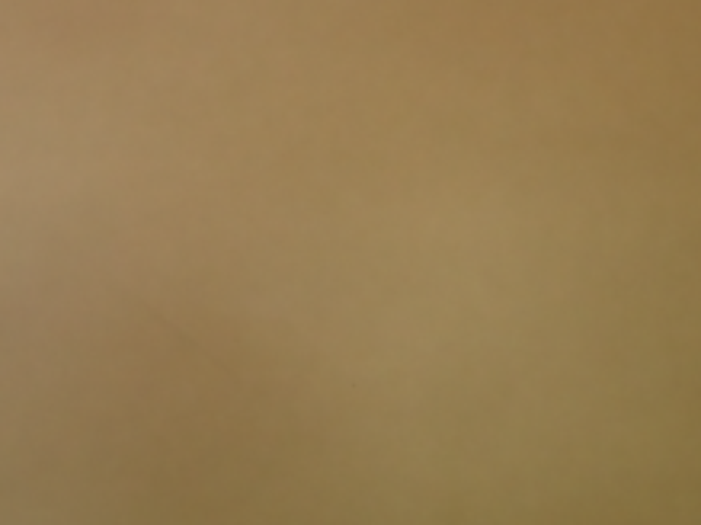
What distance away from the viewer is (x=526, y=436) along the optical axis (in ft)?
0.835

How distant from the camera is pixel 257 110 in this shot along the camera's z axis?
0.284 meters

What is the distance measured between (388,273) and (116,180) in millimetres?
90

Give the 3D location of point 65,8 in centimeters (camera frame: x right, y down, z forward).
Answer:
(-9.6, -8.4, 29.4)

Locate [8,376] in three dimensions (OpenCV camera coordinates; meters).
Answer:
(-0.105, 0.034, 0.253)

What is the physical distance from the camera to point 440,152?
0.281 meters

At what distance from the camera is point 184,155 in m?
0.279

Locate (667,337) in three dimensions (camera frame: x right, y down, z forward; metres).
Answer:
(0.086, 0.023, 0.265)

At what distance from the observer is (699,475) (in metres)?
0.253

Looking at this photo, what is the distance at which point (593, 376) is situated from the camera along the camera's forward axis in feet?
0.856

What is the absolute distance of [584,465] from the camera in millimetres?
252

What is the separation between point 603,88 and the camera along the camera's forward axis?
0.950 feet

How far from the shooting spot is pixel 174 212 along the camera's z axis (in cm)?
27.2
